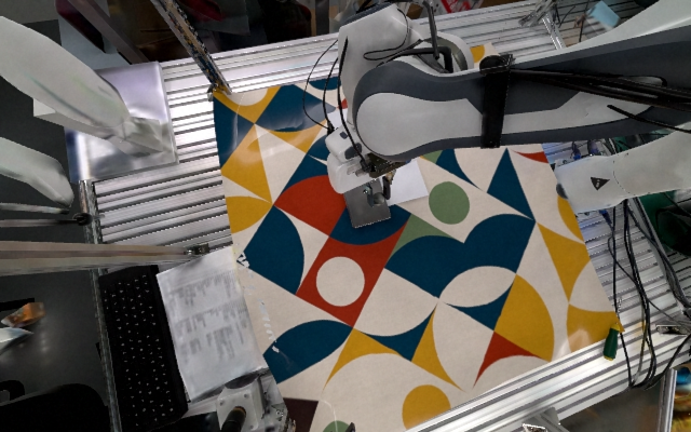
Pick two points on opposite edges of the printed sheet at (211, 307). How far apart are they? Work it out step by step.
True size: about 28.6 cm
Edges: (199, 257), (229, 381)
Size in the image = sqrt((229 - 199)^2 + (381 - 257)^2) = 128 px
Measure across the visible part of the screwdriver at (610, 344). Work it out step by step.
True size: about 9.6 cm
Edges: (608, 359), (615, 323)
Size in the image = sqrt((615 - 608)^2 + (359 - 323)^2) = 37 px
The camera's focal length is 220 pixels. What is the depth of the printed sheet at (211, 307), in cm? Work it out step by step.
Depth = focal length * true size / size in the image = 220 * 28.6 / 128 = 49.2 cm
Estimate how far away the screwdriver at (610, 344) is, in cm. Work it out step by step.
Depth = focal length * true size / size in the image = 220 * 9.6 / 37 = 57.1 cm
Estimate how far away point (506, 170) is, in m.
0.645
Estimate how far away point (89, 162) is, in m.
0.529
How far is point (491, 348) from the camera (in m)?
0.561
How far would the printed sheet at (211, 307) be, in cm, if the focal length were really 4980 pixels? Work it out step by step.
Depth = focal length * true size / size in the image = 4980 * 28.6 / 128 = 1112.7 cm
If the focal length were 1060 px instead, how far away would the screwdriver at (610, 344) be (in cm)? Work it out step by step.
Depth = focal length * true size / size in the image = 1060 * 9.6 / 37 = 275.0 cm
